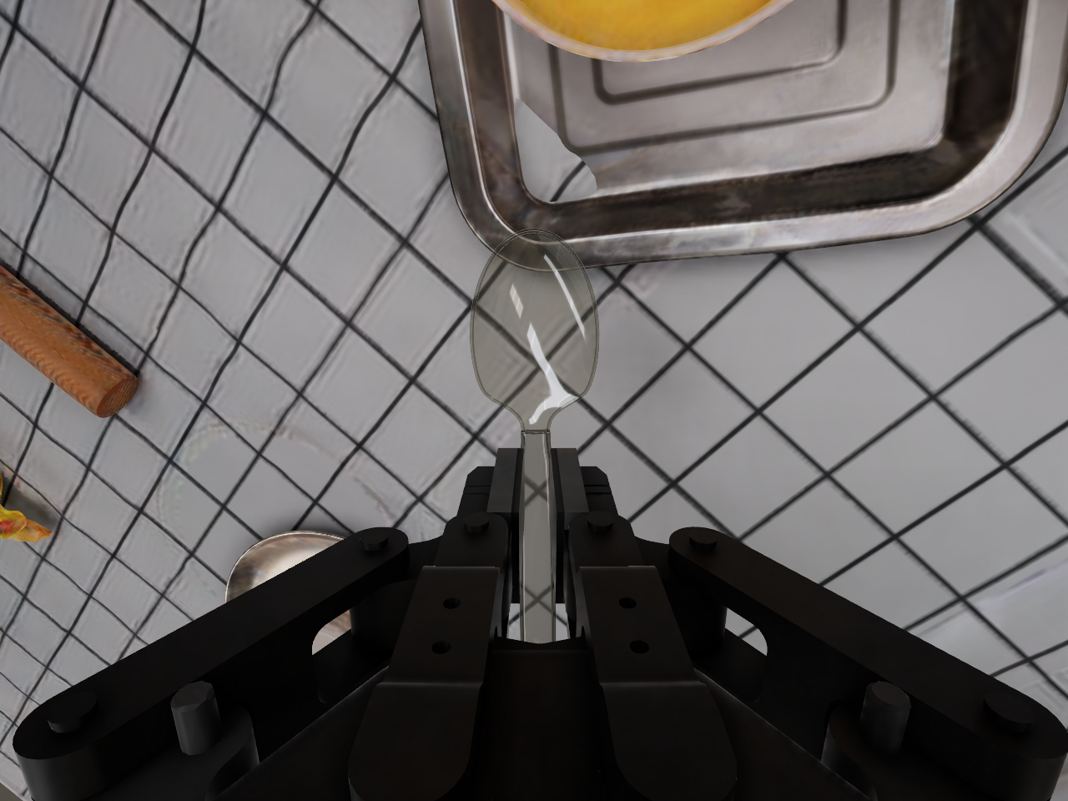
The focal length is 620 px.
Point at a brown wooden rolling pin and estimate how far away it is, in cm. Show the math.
Location: (47, 345)
Opposite edges: (35, 368), (72, 324)
Apparent size = √((72 − 35)² + (368 − 324)²) = 57 px
Physical size ≈ 2.7 cm
Distance = focal length × physical size ÷ apparent size = 620 × 2.7 ÷ 57 = 29.4 cm
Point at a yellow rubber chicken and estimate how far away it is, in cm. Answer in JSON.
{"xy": [18, 526], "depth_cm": 35.4}
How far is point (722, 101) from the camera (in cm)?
20.7
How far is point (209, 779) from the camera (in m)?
0.075
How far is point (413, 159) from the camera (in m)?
0.239
